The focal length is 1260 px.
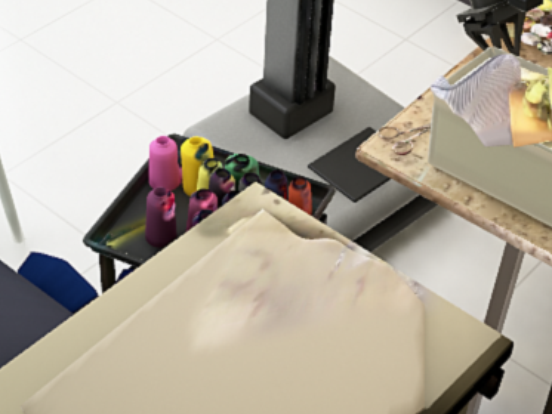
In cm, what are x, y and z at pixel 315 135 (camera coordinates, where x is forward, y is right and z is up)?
(284.7, 9.0, 16.3)

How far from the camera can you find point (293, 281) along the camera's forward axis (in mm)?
1645

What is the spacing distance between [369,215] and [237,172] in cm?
73.3

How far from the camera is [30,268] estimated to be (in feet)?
6.163

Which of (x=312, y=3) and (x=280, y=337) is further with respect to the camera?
(x=312, y=3)

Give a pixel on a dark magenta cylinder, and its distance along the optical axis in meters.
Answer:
(165,221), 1.989 meters

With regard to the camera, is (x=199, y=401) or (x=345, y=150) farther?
(x=345, y=150)

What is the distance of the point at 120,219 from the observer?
2.072 m

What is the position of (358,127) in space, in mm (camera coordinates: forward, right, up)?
(2871, 190, 181)

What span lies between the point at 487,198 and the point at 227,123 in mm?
1076

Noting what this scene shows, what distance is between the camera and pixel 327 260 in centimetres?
167.6

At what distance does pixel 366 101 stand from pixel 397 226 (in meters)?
0.326

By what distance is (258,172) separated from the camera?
205.4 cm

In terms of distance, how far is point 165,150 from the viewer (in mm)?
2060

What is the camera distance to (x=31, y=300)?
1.727m

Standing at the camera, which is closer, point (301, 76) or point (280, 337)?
point (280, 337)

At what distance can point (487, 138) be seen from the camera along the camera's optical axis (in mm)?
1751

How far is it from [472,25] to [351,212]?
74.7 centimetres
